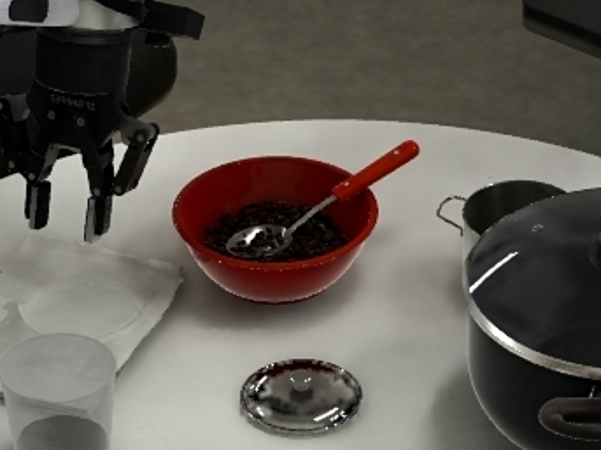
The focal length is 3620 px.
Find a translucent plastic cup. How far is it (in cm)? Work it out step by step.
Position in the image: (62, 410)
Endpoints: (7, 413), (111, 413)
Size in the image = 111 - 7 = 104 px
Actual size ≈ 7.6 cm
Depth = focal length * actual size / size in the image = 3620 * 7.6 / 104 = 264.5 cm
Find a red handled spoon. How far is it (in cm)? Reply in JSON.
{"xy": [388, 167], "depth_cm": 287.5}
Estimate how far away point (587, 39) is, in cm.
305.1
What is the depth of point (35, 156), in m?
2.841
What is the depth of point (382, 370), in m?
2.771
